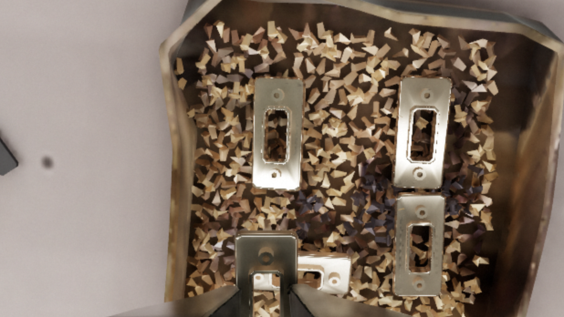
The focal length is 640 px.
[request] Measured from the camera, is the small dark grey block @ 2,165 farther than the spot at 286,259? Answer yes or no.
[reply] Yes
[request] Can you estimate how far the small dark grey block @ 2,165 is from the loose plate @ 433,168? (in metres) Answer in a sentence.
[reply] The loose plate @ 433,168 and the small dark grey block @ 2,165 sit about 0.157 metres from each other.
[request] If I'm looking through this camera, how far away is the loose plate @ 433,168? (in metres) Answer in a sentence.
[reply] Seen from the camera, the loose plate @ 433,168 lies at a depth of 0.221 metres.
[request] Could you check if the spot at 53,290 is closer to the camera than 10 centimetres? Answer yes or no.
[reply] No
